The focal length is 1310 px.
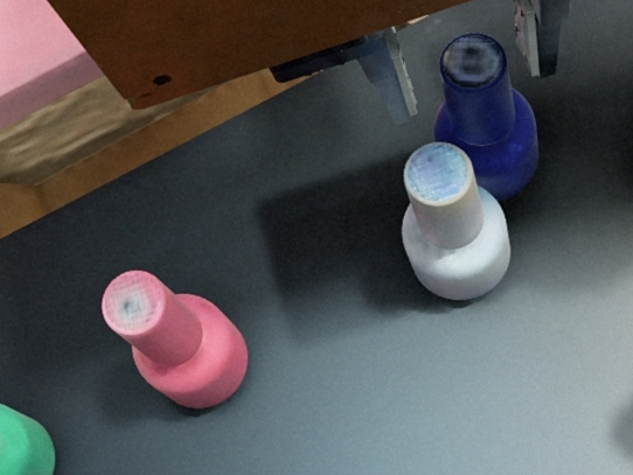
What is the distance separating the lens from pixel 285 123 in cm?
45.5

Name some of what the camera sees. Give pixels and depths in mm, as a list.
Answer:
- pink nail polish bottle (208, 379): 401 mm
- white nail polish bottle (433, 266): 396 mm

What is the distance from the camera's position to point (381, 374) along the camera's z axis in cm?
42.1

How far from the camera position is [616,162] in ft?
1.406

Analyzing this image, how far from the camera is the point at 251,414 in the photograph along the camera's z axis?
42.4 centimetres

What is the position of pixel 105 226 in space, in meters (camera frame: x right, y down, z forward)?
(-0.074, -0.004, 0.455)

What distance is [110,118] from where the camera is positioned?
630mm

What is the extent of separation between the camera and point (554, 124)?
43.7 cm

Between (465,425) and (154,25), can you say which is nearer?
(154,25)

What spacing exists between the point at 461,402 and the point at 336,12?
6.87 inches

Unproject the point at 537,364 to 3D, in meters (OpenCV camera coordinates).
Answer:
(0.068, 0.039, 0.413)

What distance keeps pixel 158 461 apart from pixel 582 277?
5.82 inches

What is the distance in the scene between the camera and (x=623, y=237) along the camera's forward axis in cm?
42.1

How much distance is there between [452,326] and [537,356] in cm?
2.8

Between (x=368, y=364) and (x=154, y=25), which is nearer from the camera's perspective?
(x=154, y=25)

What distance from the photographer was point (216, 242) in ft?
1.461

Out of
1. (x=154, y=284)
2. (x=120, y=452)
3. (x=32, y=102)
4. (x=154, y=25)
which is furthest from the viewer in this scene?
(x=120, y=452)

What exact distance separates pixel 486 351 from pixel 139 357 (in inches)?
4.28
